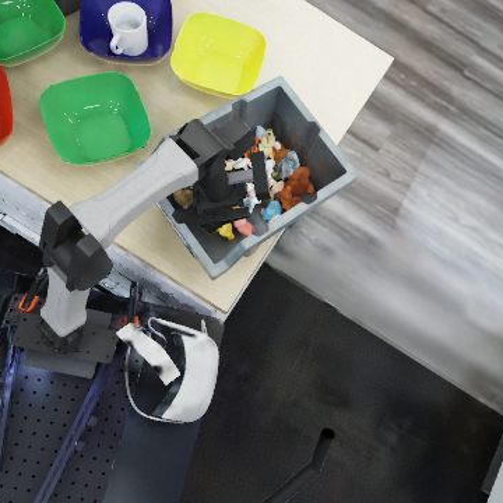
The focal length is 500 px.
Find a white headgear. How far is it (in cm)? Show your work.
Position in the image: (190, 350)
Opposite edges: (163, 320), (182, 423)
Size in pixels = √((182 − 163)² + (423 − 320)²) = 105 px
Actual size ≈ 21.4 cm
Distance from the camera = focal length × actual size ÷ size in pixels = 500 × 21.4 ÷ 105 = 101.9 cm
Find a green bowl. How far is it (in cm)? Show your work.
Position in the image: (77, 116)
Opposite edges: (47, 134), (142, 103)
Size in pixels = √((142 − 47)² + (134 − 103)²) = 100 px
Actual size ≈ 20.0 cm
Distance from the camera = focal length × actual size ÷ size in pixels = 500 × 20.0 ÷ 100 = 100.0 cm
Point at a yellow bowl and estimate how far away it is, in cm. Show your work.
Position in the image: (203, 62)
Opposite edges: (176, 41), (260, 69)
Size in pixels = √((260 − 176)² + (69 − 41)²) = 89 px
Actual size ≈ 19.8 cm
Distance from the camera = focal length × actual size ÷ size in pixels = 500 × 19.8 ÷ 89 = 111.2 cm
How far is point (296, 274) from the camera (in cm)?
202.7
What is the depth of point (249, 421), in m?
1.829
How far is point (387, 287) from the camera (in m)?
2.092
